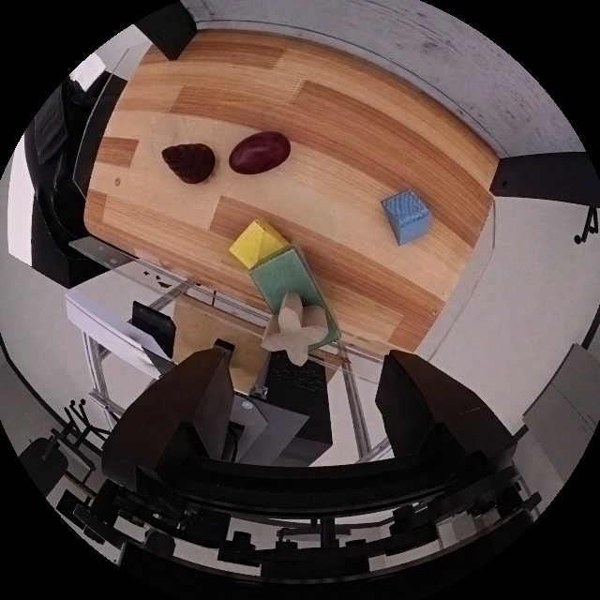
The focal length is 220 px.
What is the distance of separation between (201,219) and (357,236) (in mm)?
127

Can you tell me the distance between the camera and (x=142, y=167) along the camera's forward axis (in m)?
0.141

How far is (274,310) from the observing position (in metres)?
0.126

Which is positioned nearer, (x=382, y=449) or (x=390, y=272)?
(x=390, y=272)

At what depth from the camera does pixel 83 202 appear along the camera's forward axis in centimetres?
20.6

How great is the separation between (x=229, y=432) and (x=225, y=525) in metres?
0.103

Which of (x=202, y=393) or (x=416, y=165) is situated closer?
(x=202, y=393)

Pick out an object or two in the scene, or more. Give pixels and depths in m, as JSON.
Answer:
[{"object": "dark red egg", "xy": [269, 154], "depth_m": 0.131}, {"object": "dark red cone", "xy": [198, 166], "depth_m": 0.125}, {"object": "blue triangular roof block", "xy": [413, 217], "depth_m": 0.138}, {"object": "green arch block", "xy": [267, 273], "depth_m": 0.118}, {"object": "wooden plus", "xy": [302, 324], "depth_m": 0.104}]

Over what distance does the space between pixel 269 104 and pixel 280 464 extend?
0.597 meters

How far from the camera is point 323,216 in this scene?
0.160 metres

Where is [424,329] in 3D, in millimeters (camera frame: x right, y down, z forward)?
(122, 29, 194)

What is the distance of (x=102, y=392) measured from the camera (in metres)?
0.279

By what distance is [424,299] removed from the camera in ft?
0.599

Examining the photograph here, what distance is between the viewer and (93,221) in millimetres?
157

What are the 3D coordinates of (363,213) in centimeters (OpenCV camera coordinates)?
(4.9, -6.7, 15.8)

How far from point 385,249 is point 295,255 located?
91mm

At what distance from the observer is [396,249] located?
0.549 ft

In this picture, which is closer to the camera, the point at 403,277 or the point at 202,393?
the point at 202,393
